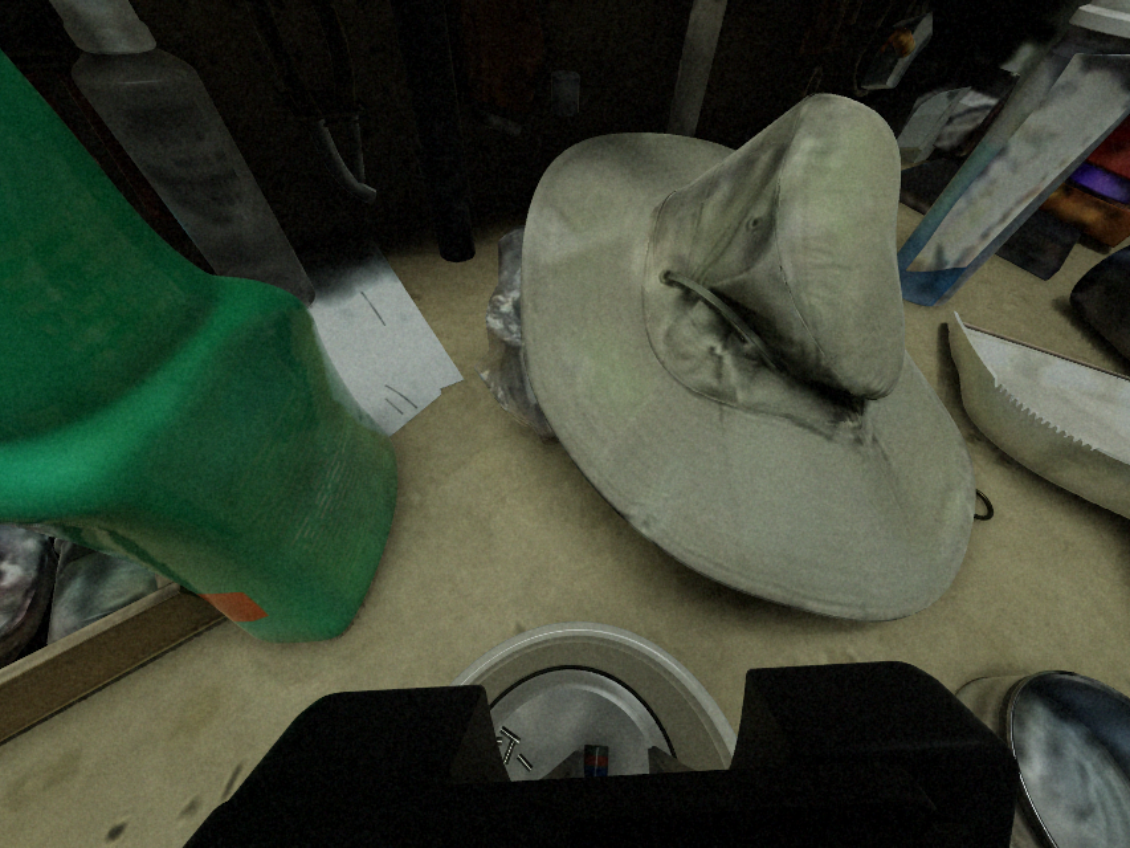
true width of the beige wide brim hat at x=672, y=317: 19.3 cm.
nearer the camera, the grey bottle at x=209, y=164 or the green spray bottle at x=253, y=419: The green spray bottle.
